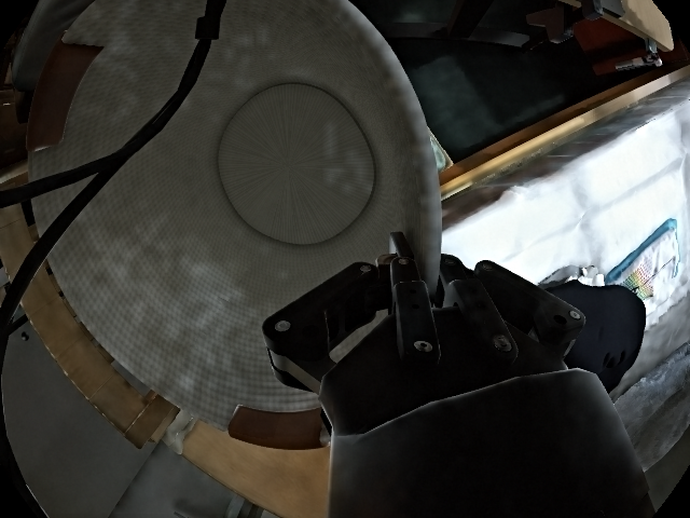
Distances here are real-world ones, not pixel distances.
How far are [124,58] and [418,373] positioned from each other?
1.026ft

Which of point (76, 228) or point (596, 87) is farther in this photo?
point (596, 87)

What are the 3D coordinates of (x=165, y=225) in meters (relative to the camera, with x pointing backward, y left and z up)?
(-0.377, 0.288, 0.054)

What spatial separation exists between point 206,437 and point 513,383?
631 mm

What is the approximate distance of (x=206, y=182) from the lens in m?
0.466

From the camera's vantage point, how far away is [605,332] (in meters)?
0.361

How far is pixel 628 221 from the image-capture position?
36.5 cm

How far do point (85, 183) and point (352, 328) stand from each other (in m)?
0.355

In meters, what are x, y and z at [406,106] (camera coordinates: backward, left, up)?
(-0.084, -0.021, 0.053)

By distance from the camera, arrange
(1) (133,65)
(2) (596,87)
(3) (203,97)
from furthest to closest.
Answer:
(2) (596,87) → (3) (203,97) → (1) (133,65)

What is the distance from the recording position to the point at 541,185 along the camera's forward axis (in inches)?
15.76

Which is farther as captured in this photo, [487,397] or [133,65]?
[133,65]

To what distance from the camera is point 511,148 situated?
0.525 m

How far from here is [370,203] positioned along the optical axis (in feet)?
1.515

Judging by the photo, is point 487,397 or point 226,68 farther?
point 226,68

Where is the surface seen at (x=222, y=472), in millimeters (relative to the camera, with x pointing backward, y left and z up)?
(-427, 262, -455)

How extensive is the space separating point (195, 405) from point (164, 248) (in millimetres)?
241

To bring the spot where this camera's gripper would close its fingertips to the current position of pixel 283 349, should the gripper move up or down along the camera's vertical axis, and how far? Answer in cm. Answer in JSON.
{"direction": "down", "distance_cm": 3.7}

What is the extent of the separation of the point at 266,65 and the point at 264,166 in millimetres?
190

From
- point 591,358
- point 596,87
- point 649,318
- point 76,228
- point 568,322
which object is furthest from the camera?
point 596,87

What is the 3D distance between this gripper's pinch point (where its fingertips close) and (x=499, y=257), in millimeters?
372

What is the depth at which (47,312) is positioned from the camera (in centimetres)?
22.0

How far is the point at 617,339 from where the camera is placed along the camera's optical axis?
0.370 m

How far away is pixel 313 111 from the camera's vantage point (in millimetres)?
412

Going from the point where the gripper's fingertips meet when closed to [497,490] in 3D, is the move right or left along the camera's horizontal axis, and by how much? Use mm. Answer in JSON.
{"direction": "left", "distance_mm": 19}

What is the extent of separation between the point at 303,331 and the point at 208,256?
40.8cm

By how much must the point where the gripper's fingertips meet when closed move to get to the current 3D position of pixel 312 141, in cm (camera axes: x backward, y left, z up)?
(-26.6, 9.5, 18.8)
